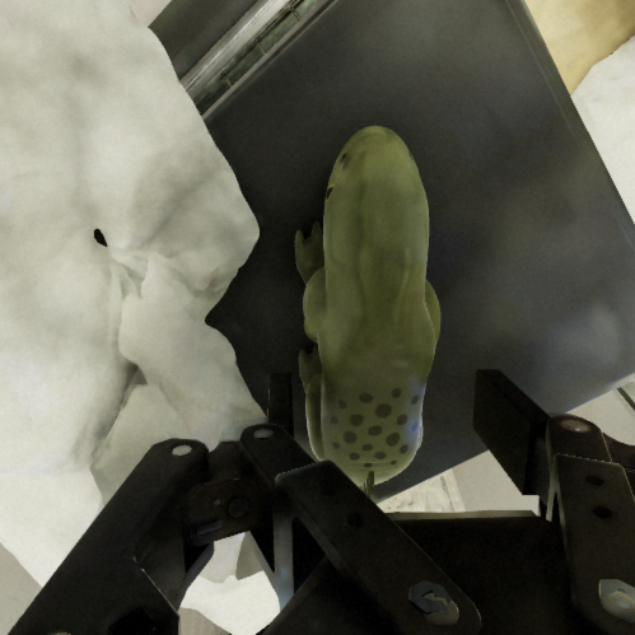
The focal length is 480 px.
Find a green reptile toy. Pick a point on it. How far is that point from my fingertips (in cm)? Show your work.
Where the fingertips would meet: at (380, 391), depth ≈ 16.6 cm
Green reptile toy: at (384, 362), depth ≈ 13.9 cm
Forward = object depth − fingertip depth = 13.9 − 16.6 = -2.7 cm
Right of the fingertips ≈ -0.3 cm
Down from the fingertips ≈ -1.4 cm
Total distance = √(forward² + right² + down²) = √((-2.7)² + (-0.3)² + (-1.4)²) = 3.1 cm
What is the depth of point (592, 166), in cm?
16.8
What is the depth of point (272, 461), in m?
0.104
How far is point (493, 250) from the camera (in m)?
0.184
